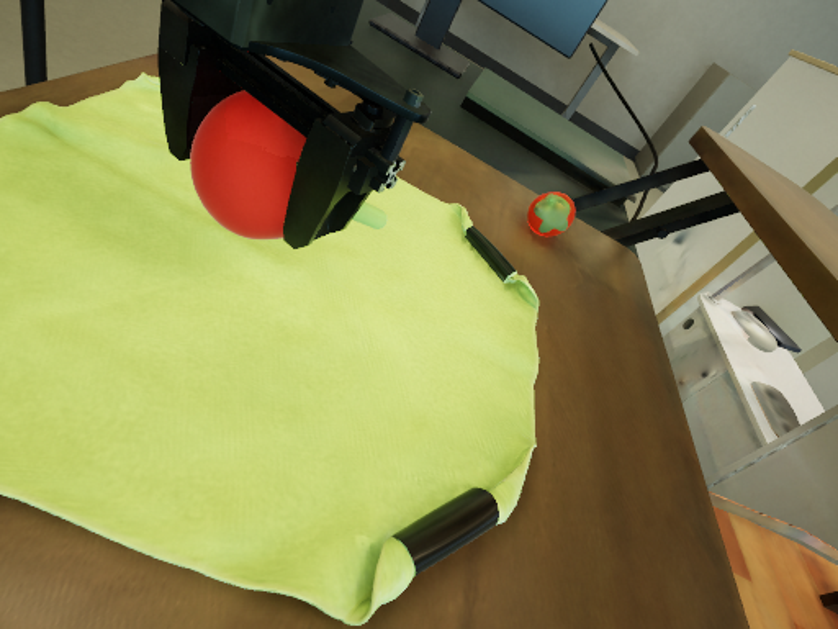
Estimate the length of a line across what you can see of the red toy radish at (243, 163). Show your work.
Physical size ≈ 4.5 cm
Edges: (228, 230), (258, 101)
Apparent size = √((258 - 228)² + (230 - 101)²) = 132 px
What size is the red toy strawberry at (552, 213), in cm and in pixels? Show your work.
Physical size ≈ 3.9 cm
Edges: (527, 213), (574, 213)
Apparent size = 574 - 527 = 47 px
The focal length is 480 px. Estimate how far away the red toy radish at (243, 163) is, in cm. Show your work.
Distance from the camera = focal length · physical size / apparent size = 480 · 4.5 / 132 = 16.4 cm
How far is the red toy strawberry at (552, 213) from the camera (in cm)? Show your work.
Distance from the camera = focal length · physical size / apparent size = 480 · 3.9 / 47 = 39.8 cm
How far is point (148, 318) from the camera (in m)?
0.190
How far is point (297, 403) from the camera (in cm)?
19.5
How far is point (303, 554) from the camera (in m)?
0.156
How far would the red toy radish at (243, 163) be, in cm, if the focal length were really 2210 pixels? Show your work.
Distance from the camera = focal length · physical size / apparent size = 2210 · 4.5 / 132 = 75.3 cm
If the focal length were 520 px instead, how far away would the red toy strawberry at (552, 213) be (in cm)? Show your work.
Distance from the camera = focal length · physical size / apparent size = 520 · 3.9 / 47 = 43.1 cm
